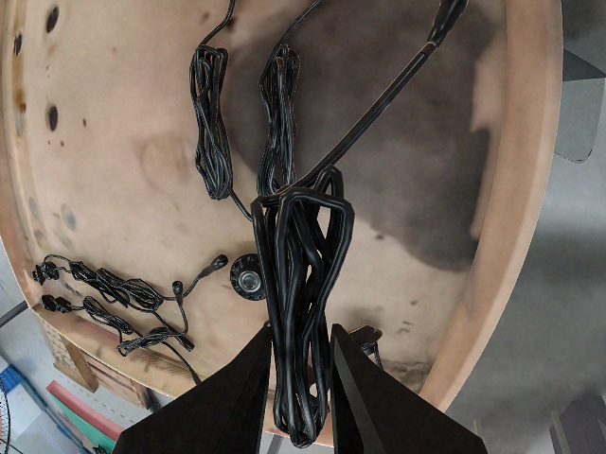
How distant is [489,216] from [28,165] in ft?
1.866

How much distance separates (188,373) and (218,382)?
0.356 m

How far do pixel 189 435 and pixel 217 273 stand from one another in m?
0.234

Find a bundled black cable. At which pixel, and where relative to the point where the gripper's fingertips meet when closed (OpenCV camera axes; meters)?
(300, 216), offset (0.000, -0.047, -0.028)

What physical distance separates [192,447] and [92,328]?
50.4 cm

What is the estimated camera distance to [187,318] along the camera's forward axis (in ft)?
1.009

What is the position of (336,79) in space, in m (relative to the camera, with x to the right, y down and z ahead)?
(0.023, -0.099, 0.180)

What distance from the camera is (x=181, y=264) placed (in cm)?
27.6

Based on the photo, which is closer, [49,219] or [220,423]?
[220,423]

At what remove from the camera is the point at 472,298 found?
0.630 feet

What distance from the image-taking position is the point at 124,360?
0.347 meters

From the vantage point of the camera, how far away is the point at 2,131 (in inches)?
11.46

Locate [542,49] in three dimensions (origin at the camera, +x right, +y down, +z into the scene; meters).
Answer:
(0.129, -0.096, 0.100)

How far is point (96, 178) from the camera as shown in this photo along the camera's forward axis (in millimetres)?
267

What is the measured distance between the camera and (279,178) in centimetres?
21.7

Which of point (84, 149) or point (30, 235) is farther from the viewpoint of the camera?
point (30, 235)

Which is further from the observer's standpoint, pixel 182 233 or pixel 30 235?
pixel 30 235

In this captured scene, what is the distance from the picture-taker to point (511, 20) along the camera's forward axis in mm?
125
